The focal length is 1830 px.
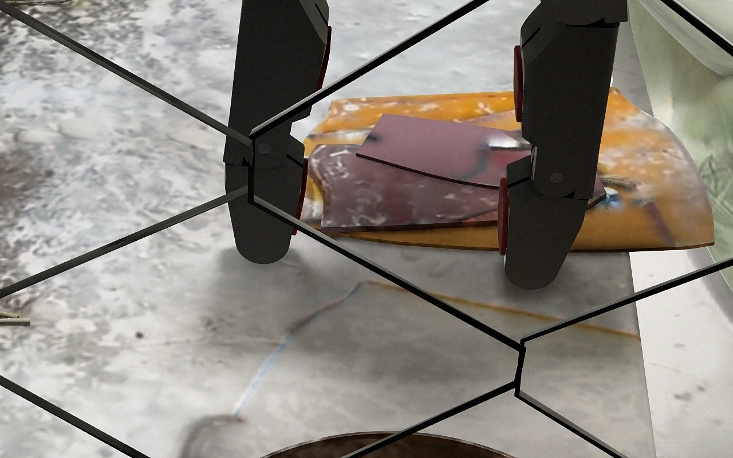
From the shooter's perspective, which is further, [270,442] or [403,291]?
[403,291]

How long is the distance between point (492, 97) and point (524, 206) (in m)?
0.16

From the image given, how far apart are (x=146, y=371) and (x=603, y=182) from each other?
0.26 m

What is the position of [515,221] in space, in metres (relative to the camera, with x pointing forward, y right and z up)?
(0.842, 0.068, 0.003)

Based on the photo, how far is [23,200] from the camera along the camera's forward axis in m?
0.92

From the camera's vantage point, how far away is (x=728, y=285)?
7.010 feet

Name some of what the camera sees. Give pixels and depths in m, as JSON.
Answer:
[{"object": "flat mauve shard", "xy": [409, 140], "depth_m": 0.946}]

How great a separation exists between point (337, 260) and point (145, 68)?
0.619 feet

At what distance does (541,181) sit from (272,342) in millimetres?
144

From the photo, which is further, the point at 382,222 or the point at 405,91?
the point at 405,91

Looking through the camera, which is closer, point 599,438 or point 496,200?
point 599,438

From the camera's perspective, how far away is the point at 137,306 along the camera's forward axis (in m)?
0.86

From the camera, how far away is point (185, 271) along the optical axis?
2.890 feet

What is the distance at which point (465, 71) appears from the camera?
3.313 ft

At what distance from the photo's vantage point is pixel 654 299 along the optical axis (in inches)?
83.31

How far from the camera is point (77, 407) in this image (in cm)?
81.1

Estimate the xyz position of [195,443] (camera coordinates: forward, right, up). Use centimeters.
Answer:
(79.7, -7.4, -9.4)

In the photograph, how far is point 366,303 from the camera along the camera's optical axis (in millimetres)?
866
